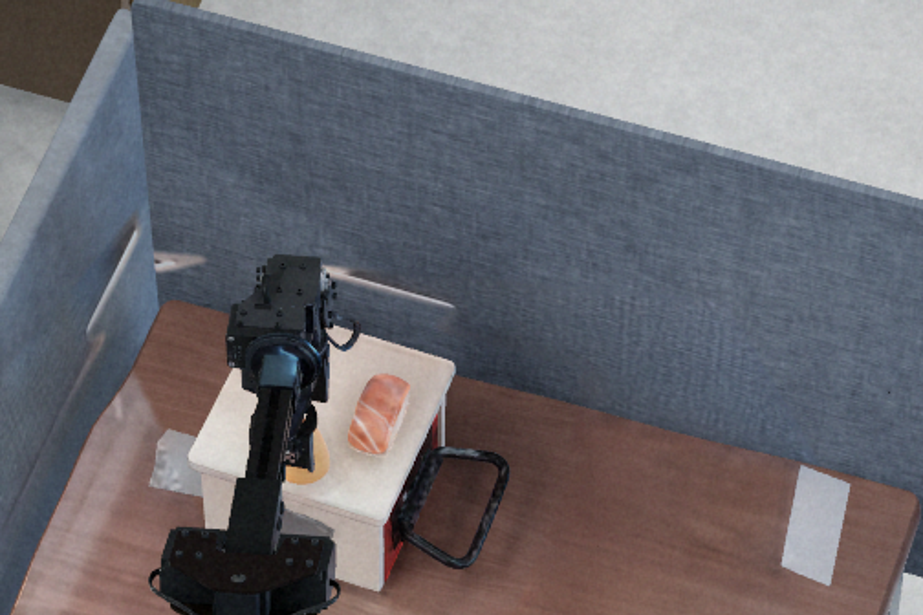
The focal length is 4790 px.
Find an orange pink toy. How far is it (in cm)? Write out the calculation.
Pixel: (380, 398)
Edges: (366, 453), (392, 375)
Size in the image = sqrt((392 - 366)**2 + (453 - 375)**2) = 82 px
True size ~ 6.0 cm
Depth = focal length * true size / size in the image = 4790 * 6.0 / 82 = 350.5 cm
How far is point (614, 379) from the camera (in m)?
3.41
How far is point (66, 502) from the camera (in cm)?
336.8
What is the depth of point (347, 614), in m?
3.32
